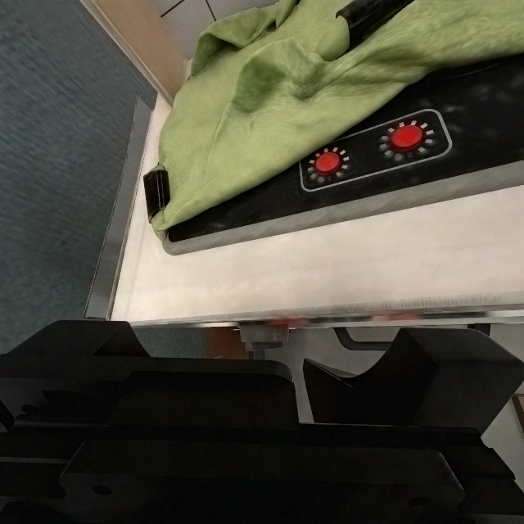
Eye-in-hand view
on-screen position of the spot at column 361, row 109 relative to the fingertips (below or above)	Above.
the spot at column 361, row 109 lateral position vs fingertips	Right: 0.050 meters.
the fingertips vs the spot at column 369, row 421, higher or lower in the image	Higher.
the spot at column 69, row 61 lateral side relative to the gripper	Left.
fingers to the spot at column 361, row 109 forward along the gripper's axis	0.022 meters.
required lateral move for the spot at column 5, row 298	Left.
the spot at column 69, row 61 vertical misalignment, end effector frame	Up: 0.242 meters.
